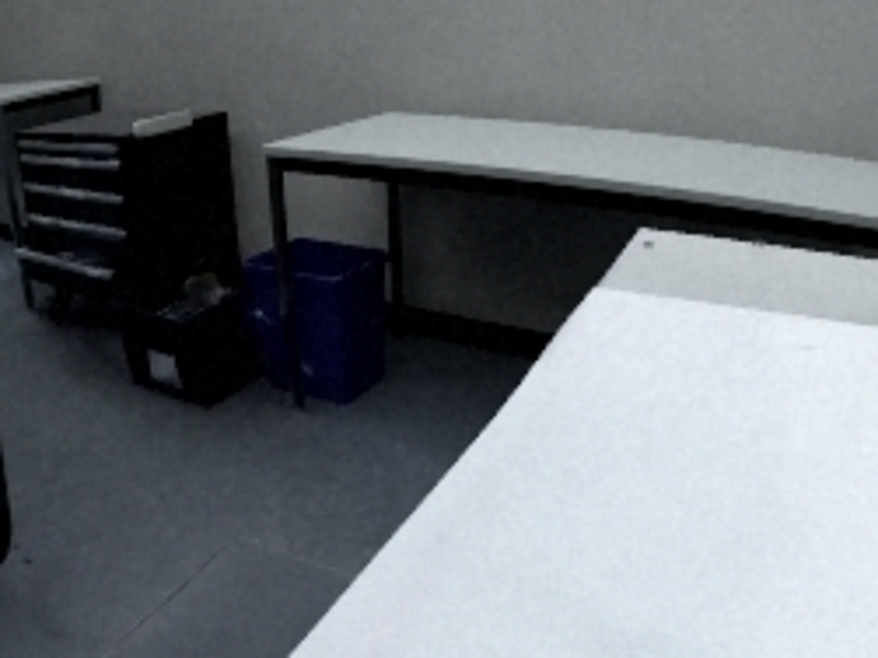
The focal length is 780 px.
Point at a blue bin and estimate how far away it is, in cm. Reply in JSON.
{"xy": [334, 302], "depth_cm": 205.2}
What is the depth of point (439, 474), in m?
1.88
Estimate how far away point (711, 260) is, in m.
0.53
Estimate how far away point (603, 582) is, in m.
0.23
